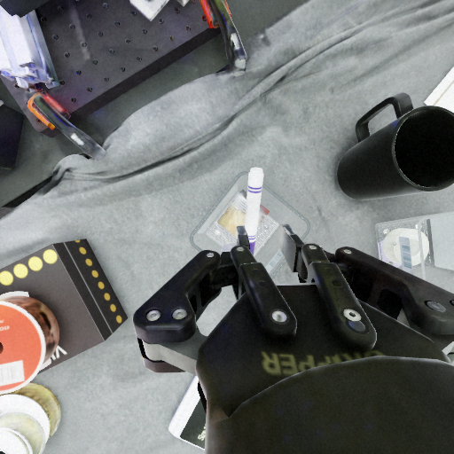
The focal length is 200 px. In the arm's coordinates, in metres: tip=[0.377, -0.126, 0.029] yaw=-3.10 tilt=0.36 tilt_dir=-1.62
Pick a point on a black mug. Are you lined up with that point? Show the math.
Black mug: at (428, 160)
Spot straight below the gripper: (249, 230)
Error right in the image ~ 0.209 m
Error up in the image ~ 0.076 m
Image right, in the arm's axes = (cos(yaw), sin(yaw)) = (cos(-3.10), sin(-3.10)) = (-0.999, -0.042)
Image up, in the arm's axes = (-sin(yaw), cos(yaw)) = (0.042, -0.999)
Move = error right * image right + error up * image up = 0.209 * (-0.999, -0.042) + 0.076 * (0.042, -0.999) = (-0.206, -0.085) m
Target = tip + move = (0.377, -0.126) + (-0.206, -0.085) = (0.171, -0.211) m
Distance to move = sqrt((-0.206)**2 + (-0.085)**2) = 0.223 m
Lined up (within 0.02 m)? 0.223 >= 0.02, so no
